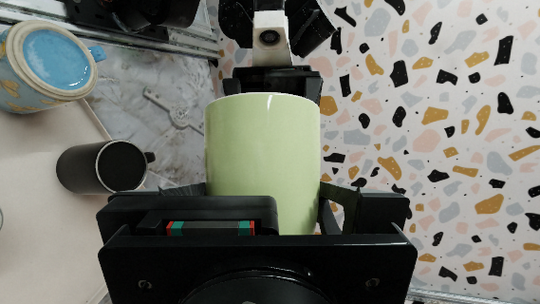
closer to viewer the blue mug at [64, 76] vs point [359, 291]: point [359, 291]
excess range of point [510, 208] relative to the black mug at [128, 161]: 8.4 inches
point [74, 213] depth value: 14.7 inches
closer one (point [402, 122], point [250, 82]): point [250, 82]
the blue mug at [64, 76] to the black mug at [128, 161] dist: 5.1 inches
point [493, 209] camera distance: 23.3 inches
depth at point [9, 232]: 12.0 inches
